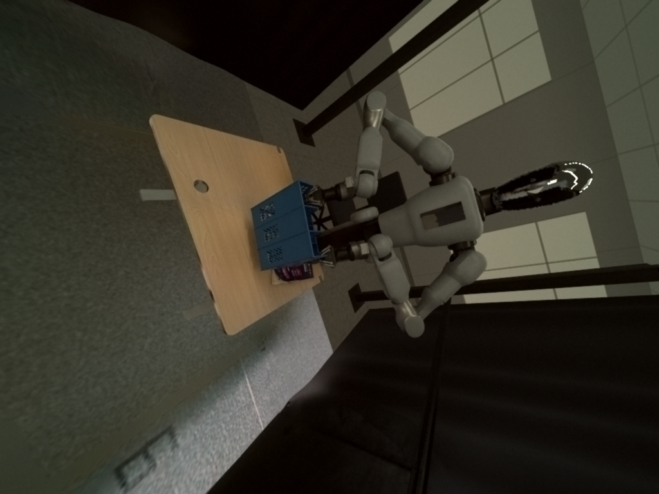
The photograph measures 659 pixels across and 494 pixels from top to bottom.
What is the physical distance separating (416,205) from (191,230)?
2.755ft

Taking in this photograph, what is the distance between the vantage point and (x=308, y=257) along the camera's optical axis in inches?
23.98

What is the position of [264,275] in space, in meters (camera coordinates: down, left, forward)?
(0.124, 0.279, 0.859)

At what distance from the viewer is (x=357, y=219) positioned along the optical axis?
985 mm

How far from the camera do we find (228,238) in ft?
2.522

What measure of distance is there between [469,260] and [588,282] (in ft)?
4.448

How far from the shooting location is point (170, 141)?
26.97 inches

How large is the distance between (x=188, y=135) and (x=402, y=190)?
156.1 centimetres

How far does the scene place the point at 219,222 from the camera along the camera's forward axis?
0.755 meters

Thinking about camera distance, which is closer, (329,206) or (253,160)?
(253,160)

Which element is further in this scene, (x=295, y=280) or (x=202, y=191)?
(x=202, y=191)

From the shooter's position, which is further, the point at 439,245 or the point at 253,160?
the point at 253,160

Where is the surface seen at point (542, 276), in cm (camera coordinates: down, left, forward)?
(21.9, -159.8, 148.9)

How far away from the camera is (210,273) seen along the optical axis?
0.692 metres

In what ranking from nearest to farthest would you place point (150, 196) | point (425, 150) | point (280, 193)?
point (280, 193)
point (425, 150)
point (150, 196)

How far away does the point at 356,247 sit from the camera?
0.759 meters

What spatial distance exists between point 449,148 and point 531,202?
0.322 metres

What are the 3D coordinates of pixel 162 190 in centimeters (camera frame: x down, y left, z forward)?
(-31.2, 92.5, 110.2)

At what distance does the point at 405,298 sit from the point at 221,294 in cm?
69.5

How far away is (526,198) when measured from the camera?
0.640 meters

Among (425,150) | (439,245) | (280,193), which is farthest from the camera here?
(439,245)

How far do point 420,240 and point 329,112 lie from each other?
1.925 meters

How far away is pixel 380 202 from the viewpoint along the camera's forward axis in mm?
1895
